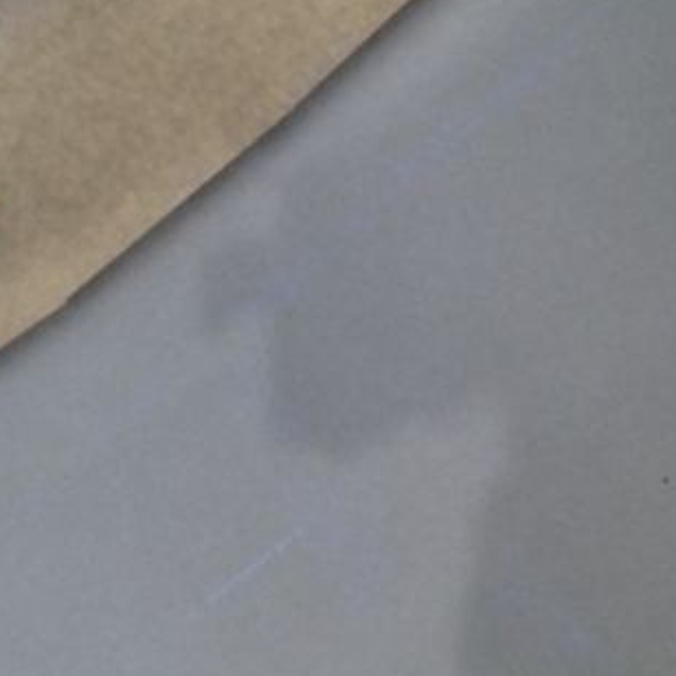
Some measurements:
camera range to the surface at (27, 207) - 0.303m
true distance the surface at (358, 3) to the surface at (525, 490) - 0.133m
the surface at (148, 464) distance from viewpoint - 0.306m
the surface at (148, 464) ↔ the surface at (431, 429) distance - 0.073m
camera depth of the surface at (525, 490) - 0.320m
